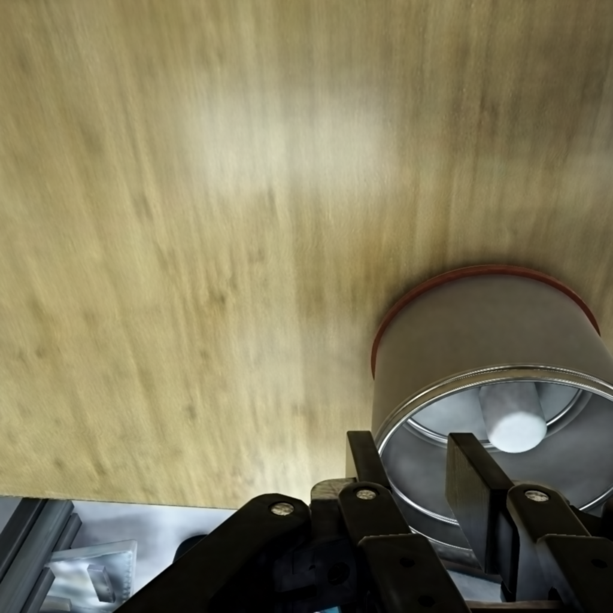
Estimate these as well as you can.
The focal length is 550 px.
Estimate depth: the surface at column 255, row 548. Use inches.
4
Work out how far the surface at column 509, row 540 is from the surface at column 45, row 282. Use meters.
0.27
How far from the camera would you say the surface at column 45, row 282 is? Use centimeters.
31
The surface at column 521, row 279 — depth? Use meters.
0.26
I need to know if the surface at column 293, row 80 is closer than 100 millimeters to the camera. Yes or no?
No.
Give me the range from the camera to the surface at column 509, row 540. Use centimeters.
12
